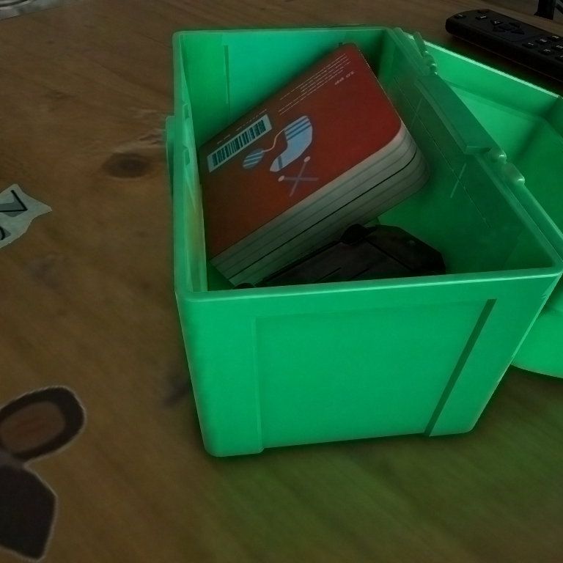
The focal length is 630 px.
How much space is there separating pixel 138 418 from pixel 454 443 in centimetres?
8.5

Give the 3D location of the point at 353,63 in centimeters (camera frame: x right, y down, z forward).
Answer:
(2.4, -7.3, 21.0)

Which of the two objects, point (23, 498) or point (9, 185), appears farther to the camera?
point (9, 185)

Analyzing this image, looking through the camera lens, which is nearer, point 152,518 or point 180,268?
point 180,268

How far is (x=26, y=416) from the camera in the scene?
16.9cm

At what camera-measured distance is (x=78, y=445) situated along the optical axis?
163mm

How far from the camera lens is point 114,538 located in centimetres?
14.5

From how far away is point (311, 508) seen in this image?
5.97 inches

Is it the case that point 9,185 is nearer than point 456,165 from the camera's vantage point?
No

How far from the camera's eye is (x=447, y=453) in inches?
6.47

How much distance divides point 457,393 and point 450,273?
3.7 centimetres

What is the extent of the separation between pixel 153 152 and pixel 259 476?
0.167 m

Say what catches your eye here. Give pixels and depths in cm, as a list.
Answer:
- black remote control (495, 35): 36.8 cm

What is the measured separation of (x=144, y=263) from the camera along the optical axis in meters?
0.219

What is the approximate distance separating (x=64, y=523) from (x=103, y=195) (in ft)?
0.457

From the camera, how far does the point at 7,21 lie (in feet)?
1.295

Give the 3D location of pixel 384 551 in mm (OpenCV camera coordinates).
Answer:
(24, 62, 144)

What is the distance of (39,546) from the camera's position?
14.3cm
